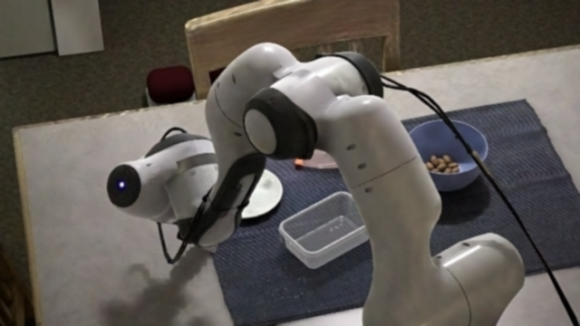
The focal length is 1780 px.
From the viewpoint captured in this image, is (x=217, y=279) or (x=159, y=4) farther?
(x=159, y=4)

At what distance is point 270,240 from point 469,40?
1.793 metres

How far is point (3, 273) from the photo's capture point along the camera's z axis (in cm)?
333.9

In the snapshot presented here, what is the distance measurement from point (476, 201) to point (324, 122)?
79.0 cm

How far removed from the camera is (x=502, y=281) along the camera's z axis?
244.7 cm

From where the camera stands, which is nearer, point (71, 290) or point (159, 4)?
point (71, 290)

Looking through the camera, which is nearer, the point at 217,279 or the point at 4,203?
the point at 217,279

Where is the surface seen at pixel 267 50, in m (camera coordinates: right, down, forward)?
(-0.032, -0.162, 2.552)

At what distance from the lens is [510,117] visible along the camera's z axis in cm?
334.0

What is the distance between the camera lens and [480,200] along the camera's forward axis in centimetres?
316.8

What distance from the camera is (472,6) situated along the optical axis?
487.1 centimetres

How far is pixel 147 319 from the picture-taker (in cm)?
297.3

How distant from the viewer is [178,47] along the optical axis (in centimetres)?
476.7

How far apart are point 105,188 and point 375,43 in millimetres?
1676

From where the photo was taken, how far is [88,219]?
3161mm

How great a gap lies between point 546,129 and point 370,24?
0.417 m

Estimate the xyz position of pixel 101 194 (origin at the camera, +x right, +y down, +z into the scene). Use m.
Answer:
(-0.340, 0.057, 3.211)

